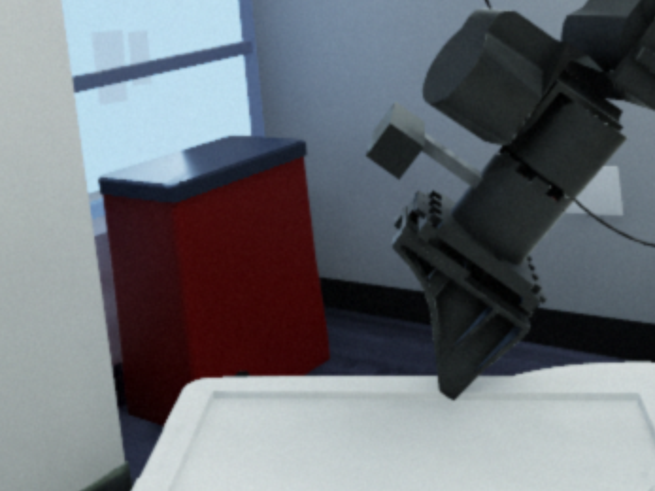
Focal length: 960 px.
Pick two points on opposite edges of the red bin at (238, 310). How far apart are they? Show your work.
True size ≈ 55.9 cm
Edges: (113, 291), (317, 265)
Size in pixels = √((317 - 113)² + (291 - 265)²) = 206 px
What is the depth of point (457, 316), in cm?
62.2
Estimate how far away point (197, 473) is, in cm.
58.4
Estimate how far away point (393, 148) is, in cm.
57.6
